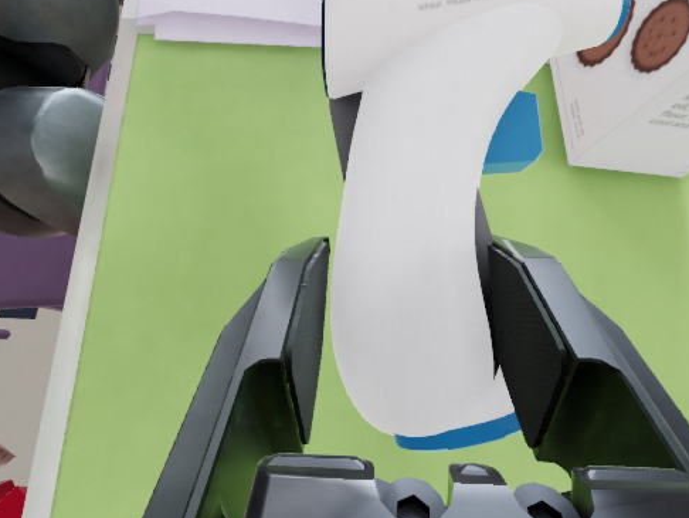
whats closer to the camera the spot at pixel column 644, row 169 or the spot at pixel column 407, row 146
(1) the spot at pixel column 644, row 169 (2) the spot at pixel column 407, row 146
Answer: 2
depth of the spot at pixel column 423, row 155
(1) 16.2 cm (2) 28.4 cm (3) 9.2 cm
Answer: 3
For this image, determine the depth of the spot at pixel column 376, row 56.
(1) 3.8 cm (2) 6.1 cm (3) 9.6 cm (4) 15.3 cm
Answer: 3
